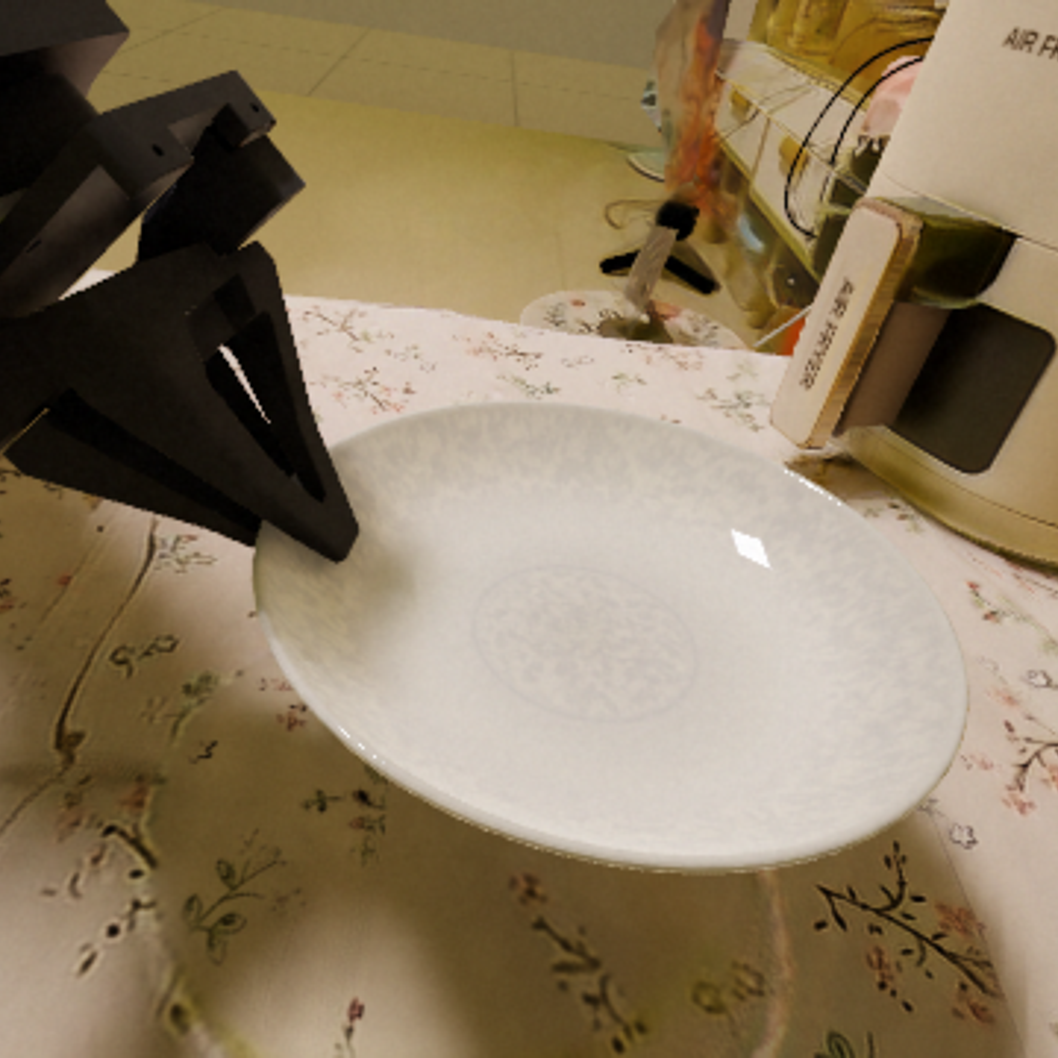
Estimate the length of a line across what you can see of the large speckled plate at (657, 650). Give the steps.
Real size ≈ 16.3 cm
Edge pixels: (258, 536), (963, 738)
Size in pixels = √((963 - 258)² + (738 - 536)²) = 733 px
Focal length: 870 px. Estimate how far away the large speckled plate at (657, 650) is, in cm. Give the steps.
Depth = focal length × real size / size in pixels = 870 × 16.3 / 733 = 19.3 cm
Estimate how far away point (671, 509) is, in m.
0.272
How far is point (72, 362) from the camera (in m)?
0.174
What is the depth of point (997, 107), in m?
0.372
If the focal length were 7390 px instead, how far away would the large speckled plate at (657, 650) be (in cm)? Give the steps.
Depth = focal length × real size / size in pixels = 7390 × 16.3 / 733 = 164.3 cm
